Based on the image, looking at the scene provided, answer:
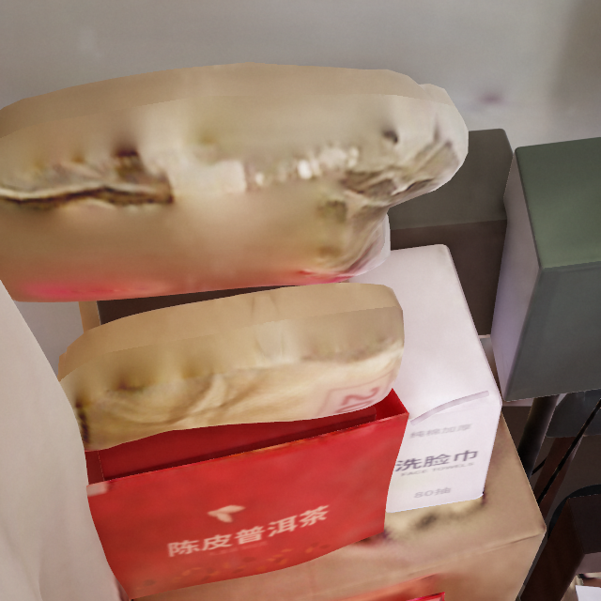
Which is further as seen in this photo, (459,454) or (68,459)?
(459,454)

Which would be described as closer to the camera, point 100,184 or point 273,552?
point 100,184

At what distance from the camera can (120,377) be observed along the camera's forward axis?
802 mm

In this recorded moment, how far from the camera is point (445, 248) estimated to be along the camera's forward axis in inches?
41.11

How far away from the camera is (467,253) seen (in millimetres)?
1059

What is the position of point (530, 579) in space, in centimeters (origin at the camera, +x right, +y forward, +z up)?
(30.2, 160.3, -36.8)

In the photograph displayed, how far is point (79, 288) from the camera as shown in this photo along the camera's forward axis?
929 mm

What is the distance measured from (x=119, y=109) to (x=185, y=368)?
191 mm

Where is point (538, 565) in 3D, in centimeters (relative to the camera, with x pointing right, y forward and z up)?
(30.4, 155.6, -33.9)

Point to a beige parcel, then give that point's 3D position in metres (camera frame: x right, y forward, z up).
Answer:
(133, 365), at (-0.110, 0.805, -0.043)

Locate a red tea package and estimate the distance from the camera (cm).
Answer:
(160, 508), 89.6 cm

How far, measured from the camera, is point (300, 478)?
91.4 centimetres

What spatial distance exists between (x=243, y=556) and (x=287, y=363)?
9.67 inches

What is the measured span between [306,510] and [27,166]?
34.3 cm

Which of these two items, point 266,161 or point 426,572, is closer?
point 266,161

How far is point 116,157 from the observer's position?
834mm

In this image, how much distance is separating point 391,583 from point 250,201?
38.0 cm

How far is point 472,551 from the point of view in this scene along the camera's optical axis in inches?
41.24

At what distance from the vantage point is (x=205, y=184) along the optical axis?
854mm
